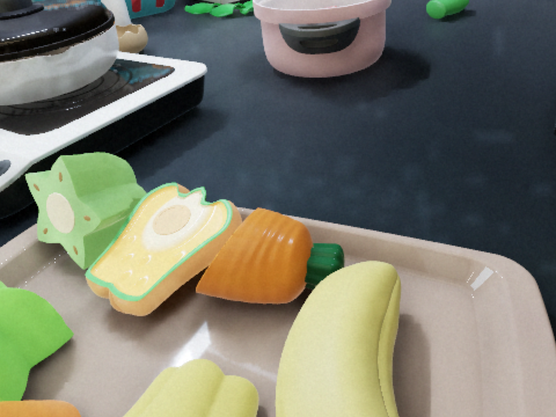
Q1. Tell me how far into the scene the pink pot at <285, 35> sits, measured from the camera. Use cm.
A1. 33.4 cm or so.

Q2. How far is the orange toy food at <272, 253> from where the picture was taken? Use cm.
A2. Looks like 15.3 cm.

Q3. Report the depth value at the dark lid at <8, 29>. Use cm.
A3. Around 26.5 cm.

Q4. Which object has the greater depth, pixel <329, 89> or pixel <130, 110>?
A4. Looks like pixel <329, 89>.

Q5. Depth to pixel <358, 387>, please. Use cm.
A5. Around 10.8 cm.

